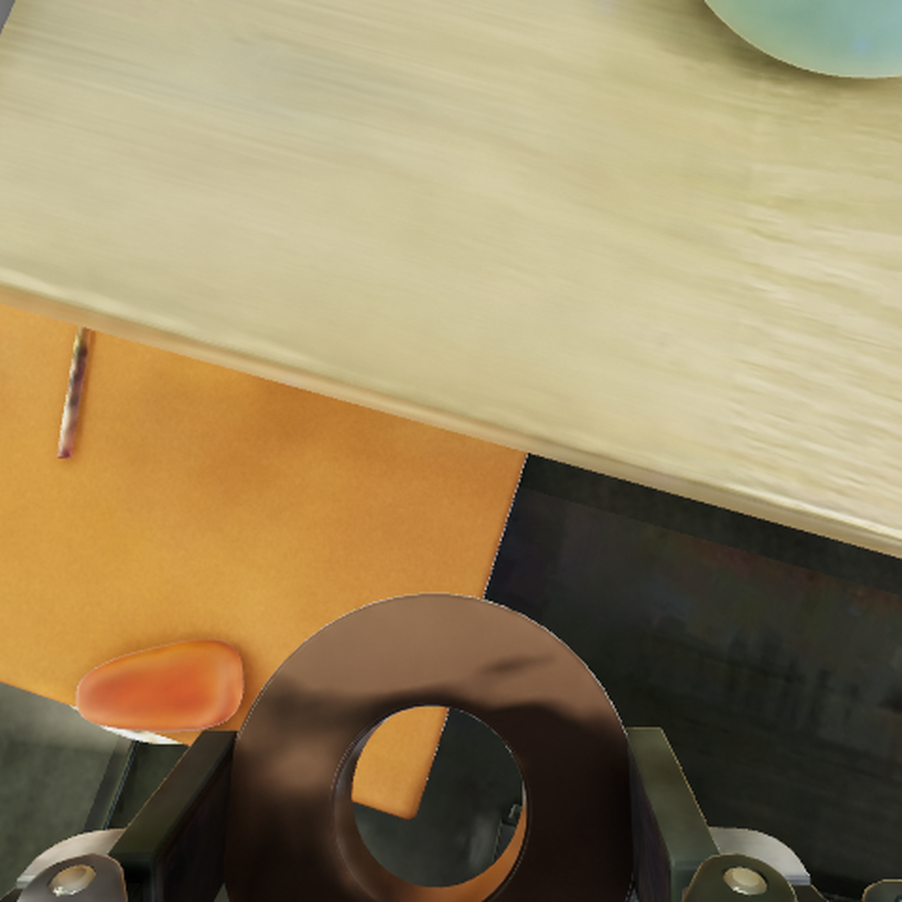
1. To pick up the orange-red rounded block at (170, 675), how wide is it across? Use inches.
1.8
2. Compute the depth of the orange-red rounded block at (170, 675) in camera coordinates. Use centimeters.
40.2
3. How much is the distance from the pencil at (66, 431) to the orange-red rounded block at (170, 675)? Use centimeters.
16.6
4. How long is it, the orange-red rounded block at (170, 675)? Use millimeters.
88
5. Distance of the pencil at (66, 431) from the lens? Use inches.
17.6
